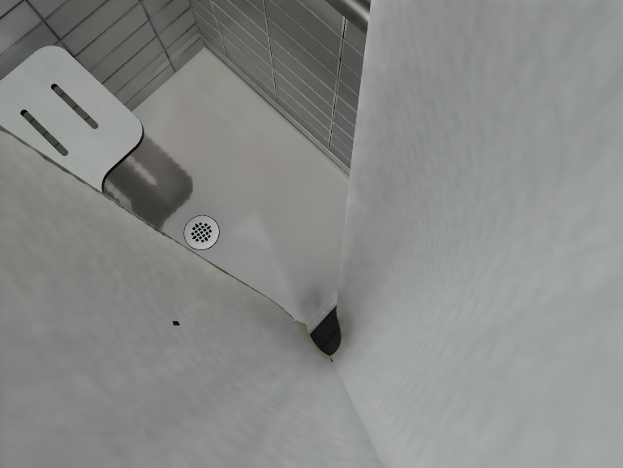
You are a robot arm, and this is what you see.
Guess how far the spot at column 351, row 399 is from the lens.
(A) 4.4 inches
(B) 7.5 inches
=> (B)
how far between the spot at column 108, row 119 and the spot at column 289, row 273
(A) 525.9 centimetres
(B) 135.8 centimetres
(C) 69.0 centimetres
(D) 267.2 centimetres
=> (C)
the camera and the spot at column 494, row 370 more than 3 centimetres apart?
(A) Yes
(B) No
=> (A)
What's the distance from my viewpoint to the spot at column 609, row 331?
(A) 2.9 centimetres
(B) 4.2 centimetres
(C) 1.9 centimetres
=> (B)
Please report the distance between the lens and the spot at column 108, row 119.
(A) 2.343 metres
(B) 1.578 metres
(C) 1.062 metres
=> (C)
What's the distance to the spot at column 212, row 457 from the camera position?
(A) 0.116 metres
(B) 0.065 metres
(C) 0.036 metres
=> (B)
